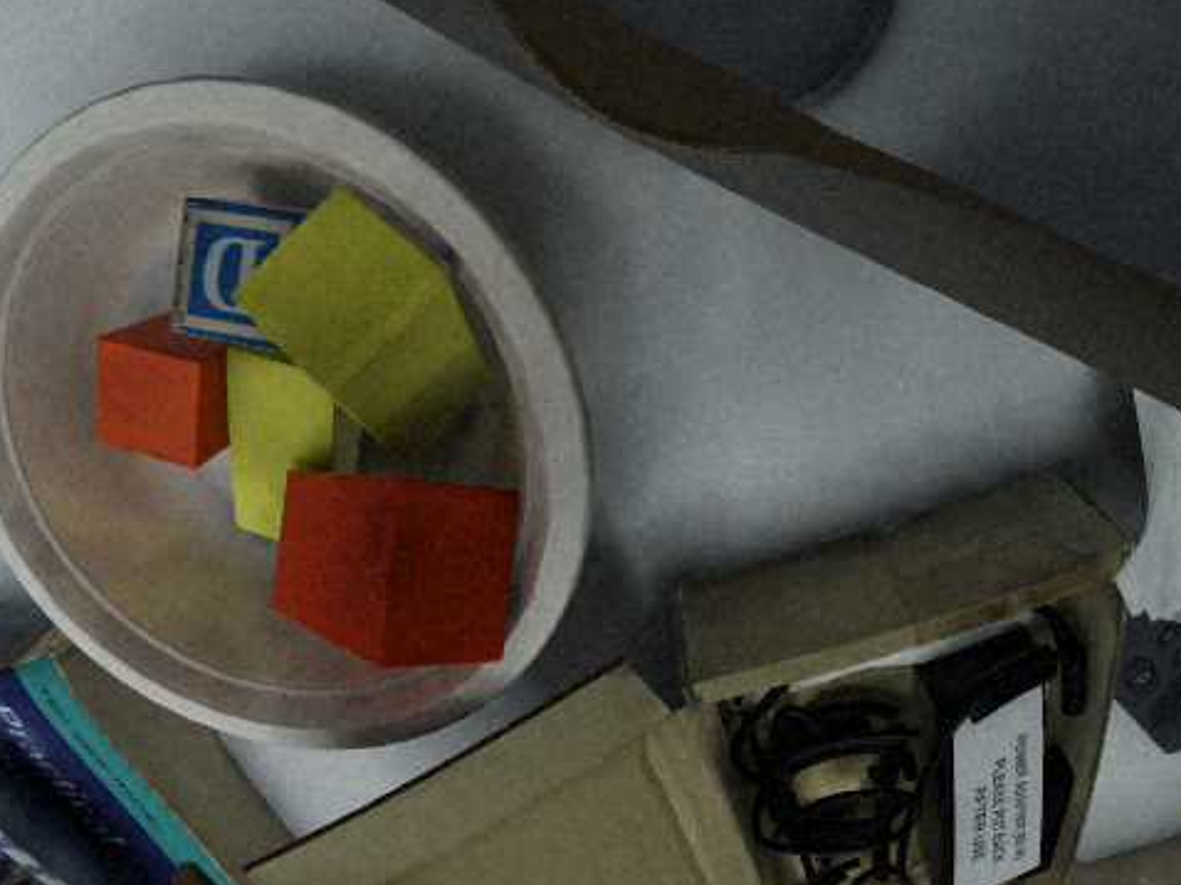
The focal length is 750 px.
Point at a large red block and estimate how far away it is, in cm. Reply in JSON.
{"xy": [413, 535], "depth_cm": 13.4}
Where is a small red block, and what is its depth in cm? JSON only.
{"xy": [174, 423], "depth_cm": 15.7}
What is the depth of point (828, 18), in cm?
14.3
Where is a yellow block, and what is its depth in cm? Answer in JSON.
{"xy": [379, 305], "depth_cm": 12.1}
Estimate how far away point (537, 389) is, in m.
0.13
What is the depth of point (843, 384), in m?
0.19
